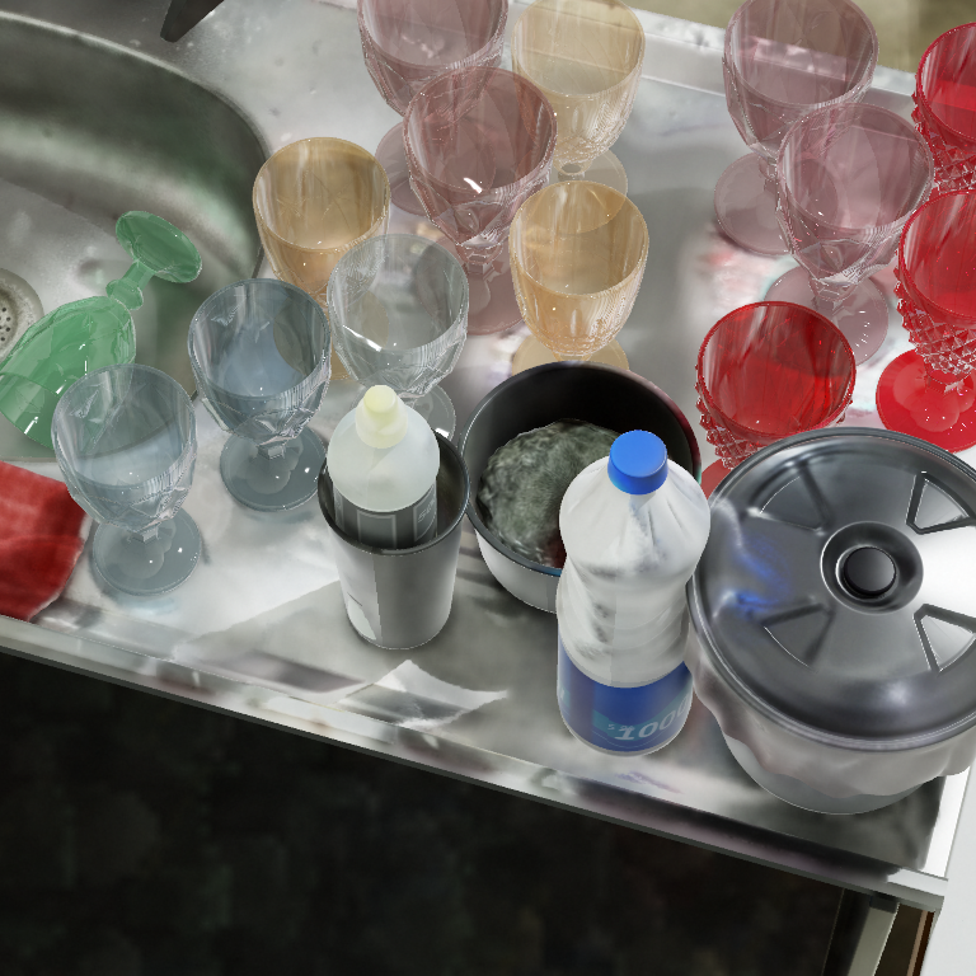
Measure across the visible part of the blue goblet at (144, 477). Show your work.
Actual size ≈ 7.1 cm
Edge pixels: (71, 494), (195, 466)
Size in the image = √((195 - 71)² + (494 - 466)²) = 127 px
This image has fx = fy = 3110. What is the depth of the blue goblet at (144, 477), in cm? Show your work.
Distance = focal length · actual size / size in the image = 3110 · 7.1 / 127 = 173.9 cm
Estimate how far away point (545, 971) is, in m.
2.605
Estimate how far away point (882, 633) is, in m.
1.602
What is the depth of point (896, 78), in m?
1.966
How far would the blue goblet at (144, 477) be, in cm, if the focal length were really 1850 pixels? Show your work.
Distance = focal length · actual size / size in the image = 1850 · 7.1 / 127 = 103.4 cm
